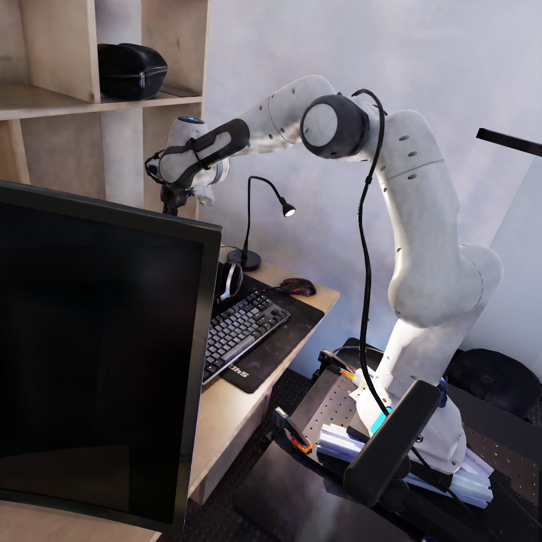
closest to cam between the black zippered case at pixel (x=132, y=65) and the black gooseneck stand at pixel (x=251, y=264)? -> the black zippered case
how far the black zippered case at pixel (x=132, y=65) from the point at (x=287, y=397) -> 1464 millimetres
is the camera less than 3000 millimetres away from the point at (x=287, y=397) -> yes
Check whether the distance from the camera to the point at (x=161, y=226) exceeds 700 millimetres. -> no
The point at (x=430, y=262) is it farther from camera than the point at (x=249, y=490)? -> no
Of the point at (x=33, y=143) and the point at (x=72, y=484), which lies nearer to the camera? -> the point at (x=72, y=484)
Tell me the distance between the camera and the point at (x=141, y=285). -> 376 millimetres
